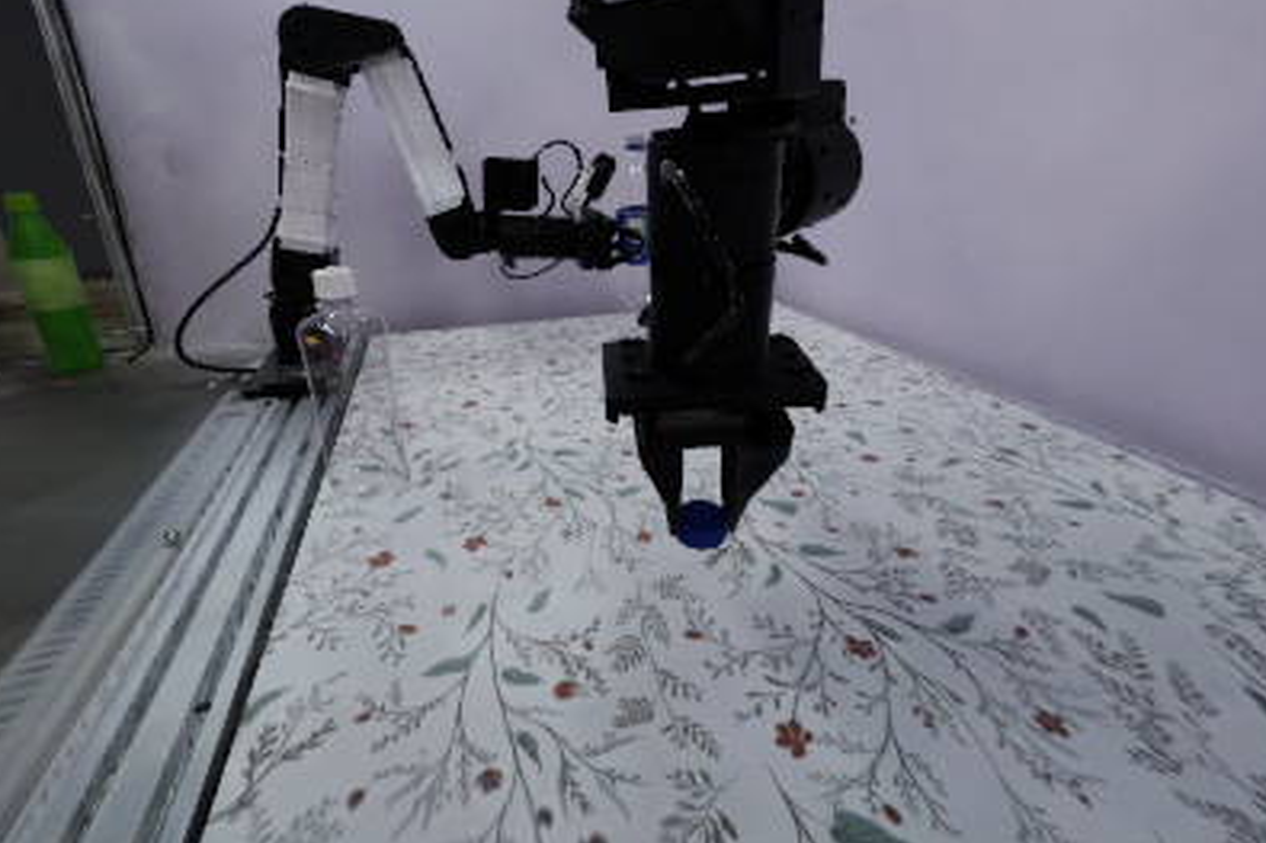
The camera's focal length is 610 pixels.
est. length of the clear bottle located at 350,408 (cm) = 16.1
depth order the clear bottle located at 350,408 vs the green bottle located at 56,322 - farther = green bottle
